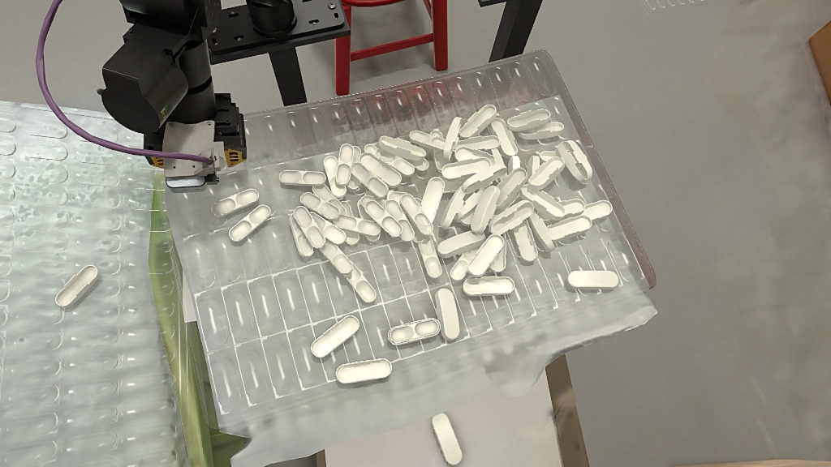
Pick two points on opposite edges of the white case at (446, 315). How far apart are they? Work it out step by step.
Actual span ≈ 6.8 cm
Endpoints: (442, 288), (451, 340)
Apparent span = √((451 − 442)² + (340 − 288)²) = 53 px
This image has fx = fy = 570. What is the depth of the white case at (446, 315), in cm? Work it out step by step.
Distance = focal length × actual span / apparent span = 570 × 6.8 / 53 = 73.1 cm
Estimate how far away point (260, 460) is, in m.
0.662
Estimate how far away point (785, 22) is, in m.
1.681
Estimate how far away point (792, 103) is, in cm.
158.6
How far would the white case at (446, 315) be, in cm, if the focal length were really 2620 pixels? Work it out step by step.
Distance = focal length × actual span / apparent span = 2620 × 6.8 / 53 = 336.2 cm
